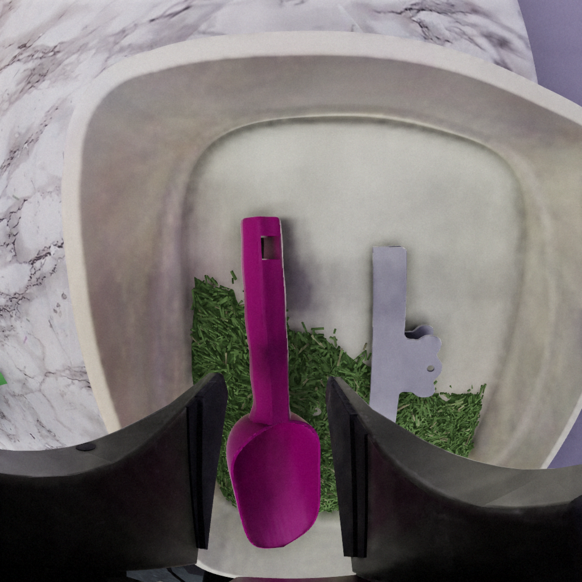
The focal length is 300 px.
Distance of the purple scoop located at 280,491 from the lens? ~0.187 m
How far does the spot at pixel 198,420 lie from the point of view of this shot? ~0.089 m
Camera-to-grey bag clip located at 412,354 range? ~0.173 m
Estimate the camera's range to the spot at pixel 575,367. ~0.124 m
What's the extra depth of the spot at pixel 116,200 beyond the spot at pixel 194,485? ~0.028 m
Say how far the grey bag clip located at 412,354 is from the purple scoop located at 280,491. ~0.137 m
